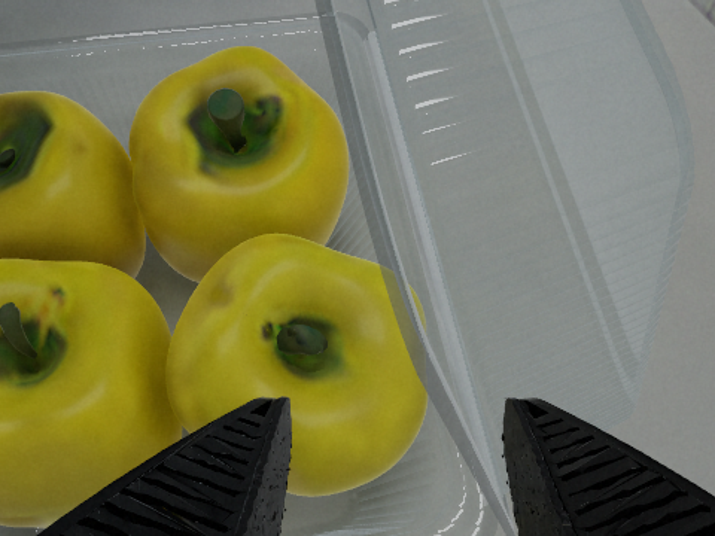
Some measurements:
the depth at the spot at pixel x=614, y=462? No need to be exact. -> 11 cm
From where this photo was taken, how far away is the round yellow produce at x=212, y=164? No need to be exact. -> 27 cm
Compared with the spot at pixel x=669, y=426, is the spot at pixel x=332, y=395 closer to the camera? (Y/N) -> Y
Pick the farther one: the spot at pixel x=541, y=499 or the spot at pixel x=110, y=395. -> the spot at pixel x=110, y=395
Guess how far the spot at pixel x=694, y=210 is from the lens. No need to be exact. -> 36 cm
